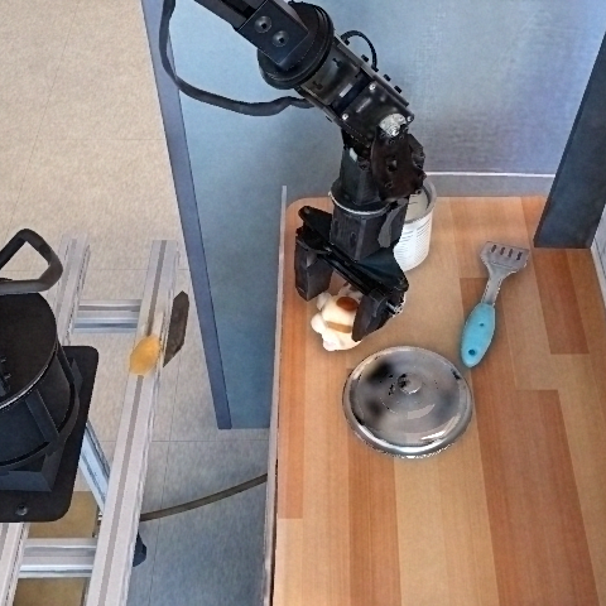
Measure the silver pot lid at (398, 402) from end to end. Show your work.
Physical size ≈ 9.0 cm
Opposite edges: (342, 402), (473, 402)
Size in pixels = 473 − 342 = 131 px
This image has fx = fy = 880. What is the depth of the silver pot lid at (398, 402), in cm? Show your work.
Depth = focal length × physical size / size in pixels = 880 × 9.0 / 131 = 60.5 cm
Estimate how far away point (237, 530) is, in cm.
110.4
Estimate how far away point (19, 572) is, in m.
0.566
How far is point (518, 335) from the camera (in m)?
0.645
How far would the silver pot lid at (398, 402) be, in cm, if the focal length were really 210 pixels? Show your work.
Depth = focal length × physical size / size in pixels = 210 × 9.0 / 131 = 14.4 cm
